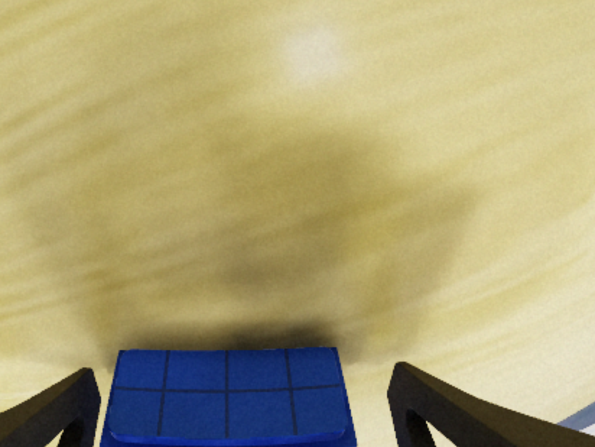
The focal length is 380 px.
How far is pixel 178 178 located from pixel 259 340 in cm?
5.4

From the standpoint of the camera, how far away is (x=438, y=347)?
120mm

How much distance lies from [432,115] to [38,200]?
83mm

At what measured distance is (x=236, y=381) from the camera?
0.297 ft

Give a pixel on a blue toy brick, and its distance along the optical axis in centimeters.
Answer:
(149, 405), 8.1 centimeters

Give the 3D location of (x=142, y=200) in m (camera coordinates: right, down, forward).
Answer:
(-0.031, -0.005, 0.071)

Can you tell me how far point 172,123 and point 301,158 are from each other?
0.97 inches

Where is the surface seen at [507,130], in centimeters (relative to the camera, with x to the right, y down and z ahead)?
(4.7, -2.0, 7.4)

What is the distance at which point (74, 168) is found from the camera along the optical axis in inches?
2.53

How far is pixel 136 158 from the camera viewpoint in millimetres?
66

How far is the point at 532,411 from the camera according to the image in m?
0.196

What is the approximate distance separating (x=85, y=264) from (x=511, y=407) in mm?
222

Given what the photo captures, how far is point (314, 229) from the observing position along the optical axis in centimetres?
8.2

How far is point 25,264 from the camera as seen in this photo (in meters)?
0.076

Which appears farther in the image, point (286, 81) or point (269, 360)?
point (269, 360)

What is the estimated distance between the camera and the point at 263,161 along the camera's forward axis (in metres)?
0.070

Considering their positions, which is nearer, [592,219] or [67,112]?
[67,112]
